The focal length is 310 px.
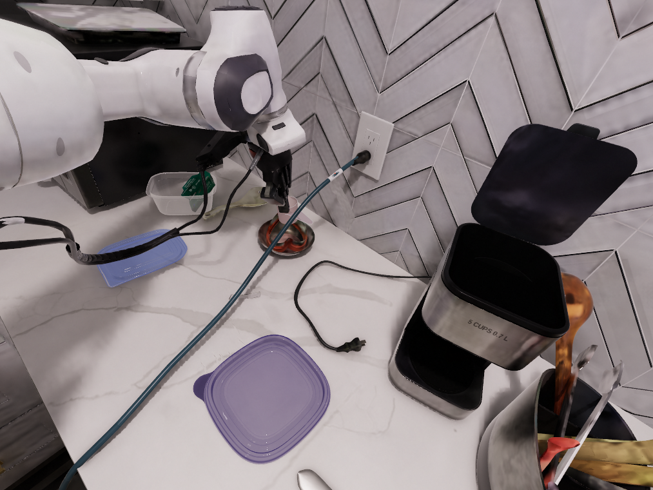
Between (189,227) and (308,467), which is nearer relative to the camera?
(308,467)

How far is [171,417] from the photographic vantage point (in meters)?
0.44

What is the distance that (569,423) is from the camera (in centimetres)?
39.1

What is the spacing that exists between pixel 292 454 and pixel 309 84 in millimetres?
689

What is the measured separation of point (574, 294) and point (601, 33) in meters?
0.32

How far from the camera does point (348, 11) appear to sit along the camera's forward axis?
555 millimetres

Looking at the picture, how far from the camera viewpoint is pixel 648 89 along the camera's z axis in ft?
1.20

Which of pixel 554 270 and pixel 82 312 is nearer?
pixel 554 270

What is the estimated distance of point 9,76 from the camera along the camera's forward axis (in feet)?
0.60

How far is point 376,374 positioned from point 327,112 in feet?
1.78

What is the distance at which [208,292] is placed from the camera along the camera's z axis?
0.61 metres

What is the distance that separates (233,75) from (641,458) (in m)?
0.62

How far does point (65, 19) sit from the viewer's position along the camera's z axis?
2.012 feet

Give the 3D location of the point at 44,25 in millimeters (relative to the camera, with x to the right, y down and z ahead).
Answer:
(-596, -463, 653)

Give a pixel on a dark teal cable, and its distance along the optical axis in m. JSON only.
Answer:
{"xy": [144, 393], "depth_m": 0.427}

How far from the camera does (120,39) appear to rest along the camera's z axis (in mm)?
639

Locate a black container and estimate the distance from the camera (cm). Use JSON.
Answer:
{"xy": [476, 325], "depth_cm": 36.3}

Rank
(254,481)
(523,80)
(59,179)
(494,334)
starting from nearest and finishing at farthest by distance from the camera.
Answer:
(494,334)
(254,481)
(523,80)
(59,179)

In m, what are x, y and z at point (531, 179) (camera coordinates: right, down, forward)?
(0.258, -0.082, 0.391)

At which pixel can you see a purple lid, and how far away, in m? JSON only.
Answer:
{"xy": [258, 427], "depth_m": 0.445}
